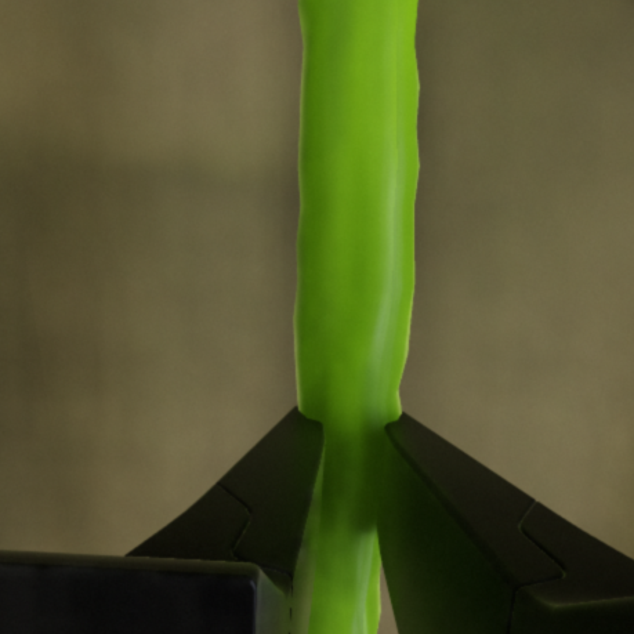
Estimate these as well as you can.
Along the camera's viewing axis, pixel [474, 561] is seven centimetres out.
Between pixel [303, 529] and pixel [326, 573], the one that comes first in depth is pixel [303, 529].
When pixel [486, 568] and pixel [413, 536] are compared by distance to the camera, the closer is pixel [486, 568].
